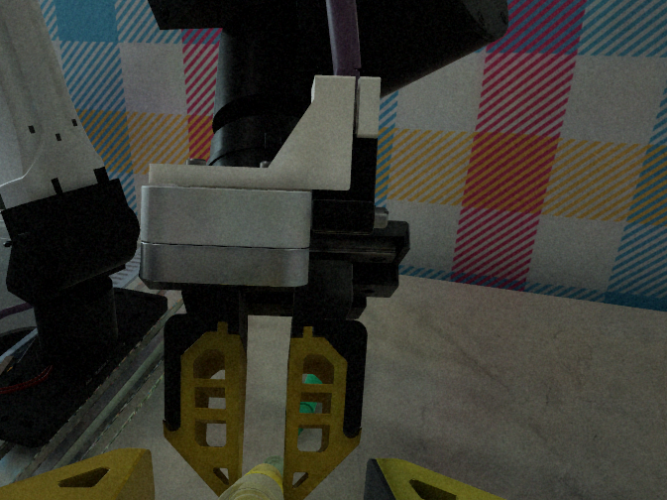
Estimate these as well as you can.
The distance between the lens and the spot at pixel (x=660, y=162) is 606 mm.
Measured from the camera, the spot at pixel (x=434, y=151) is 644 mm away.
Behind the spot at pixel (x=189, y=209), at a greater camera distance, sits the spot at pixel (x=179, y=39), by 522 mm.
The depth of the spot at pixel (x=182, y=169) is 133 mm.
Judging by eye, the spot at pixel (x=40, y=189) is 346 mm from the camera.
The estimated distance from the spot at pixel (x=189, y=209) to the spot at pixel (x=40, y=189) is 279 mm.
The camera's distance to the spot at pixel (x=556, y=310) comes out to 596 mm.
